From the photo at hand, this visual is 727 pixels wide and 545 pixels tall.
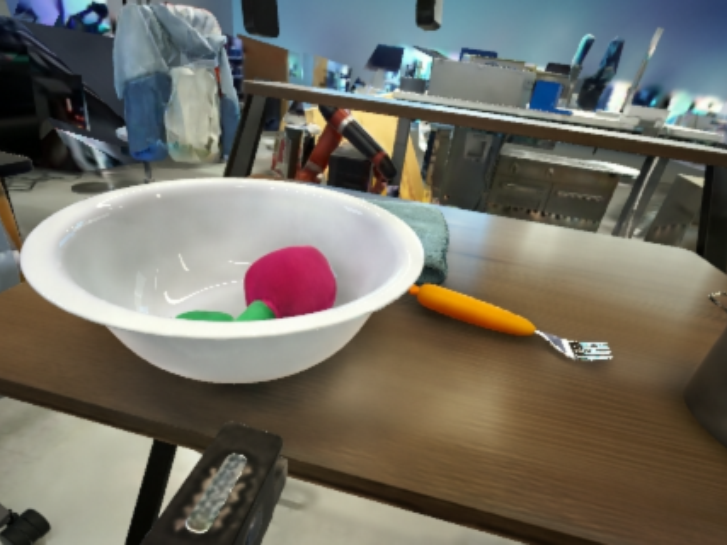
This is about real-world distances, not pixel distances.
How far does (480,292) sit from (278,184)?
0.198 meters

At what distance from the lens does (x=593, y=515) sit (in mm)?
170

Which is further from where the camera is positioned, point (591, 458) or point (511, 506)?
point (591, 458)

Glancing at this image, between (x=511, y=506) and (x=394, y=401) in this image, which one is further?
(x=394, y=401)

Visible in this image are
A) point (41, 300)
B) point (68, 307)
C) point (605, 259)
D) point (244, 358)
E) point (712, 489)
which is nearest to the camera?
point (68, 307)

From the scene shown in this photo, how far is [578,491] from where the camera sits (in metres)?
0.179

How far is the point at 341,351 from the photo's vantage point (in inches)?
9.67

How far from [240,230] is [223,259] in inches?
1.06

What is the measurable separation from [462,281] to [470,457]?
0.618 feet

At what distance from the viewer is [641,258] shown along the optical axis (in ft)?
1.537

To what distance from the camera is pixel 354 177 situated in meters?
1.759

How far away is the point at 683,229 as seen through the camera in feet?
5.326

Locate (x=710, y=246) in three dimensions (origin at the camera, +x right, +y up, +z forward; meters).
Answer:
(0.448, 0.034, 0.498)

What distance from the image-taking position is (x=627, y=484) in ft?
0.611

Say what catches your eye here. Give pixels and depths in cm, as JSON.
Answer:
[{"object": "fork", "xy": [504, 322], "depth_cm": 27.8}, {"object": "white bowl", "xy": [145, 251], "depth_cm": 25.7}]

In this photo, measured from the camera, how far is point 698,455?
20.8 centimetres

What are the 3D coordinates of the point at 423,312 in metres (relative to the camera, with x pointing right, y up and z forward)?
(0.046, -0.031, 0.299)
